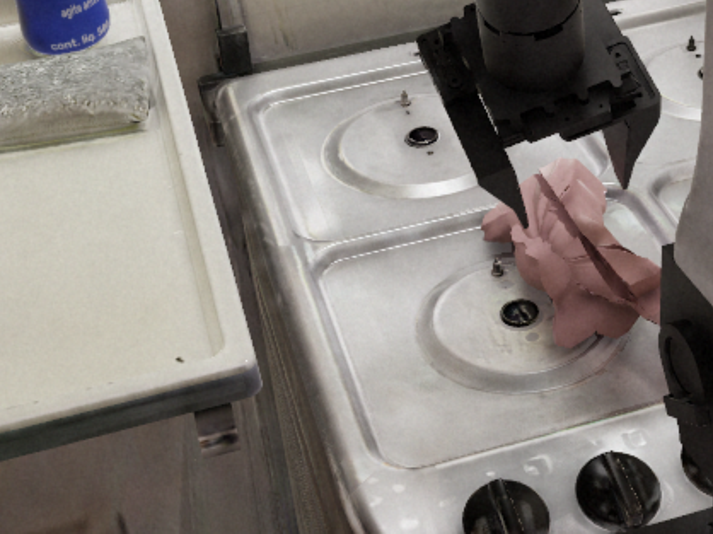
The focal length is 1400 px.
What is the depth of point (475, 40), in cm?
79.6
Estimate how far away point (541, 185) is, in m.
0.927
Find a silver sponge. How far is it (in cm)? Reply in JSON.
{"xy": [45, 89], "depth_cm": 96.0}
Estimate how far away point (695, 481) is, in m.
0.755
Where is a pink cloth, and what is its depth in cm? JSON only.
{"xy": [567, 226], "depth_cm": 88.1}
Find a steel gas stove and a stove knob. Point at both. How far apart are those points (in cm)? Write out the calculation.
Steel gas stove: pixel (324, 449), depth ~ 80.1 cm
Stove knob: pixel (637, 493), depth ~ 74.4 cm
Gap in the image plane ~ 17.2 cm
Depth gap = 80.1 - 74.4 = 5.7 cm
Total distance = sqrt(gap in the image plane**2 + depth gap**2) = sqrt(17.2**2 + 5.7**2) = 18.1 cm
